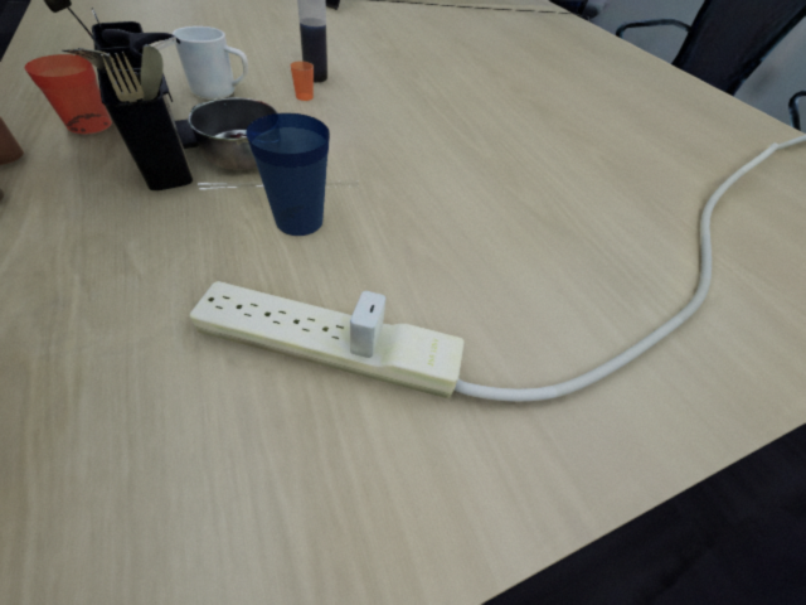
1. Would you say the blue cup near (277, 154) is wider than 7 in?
Nope.
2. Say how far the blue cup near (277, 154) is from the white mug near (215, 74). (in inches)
15.7 in.
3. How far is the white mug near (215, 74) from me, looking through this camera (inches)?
25.3 in.
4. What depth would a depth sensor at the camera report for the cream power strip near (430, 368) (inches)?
13.4 in.
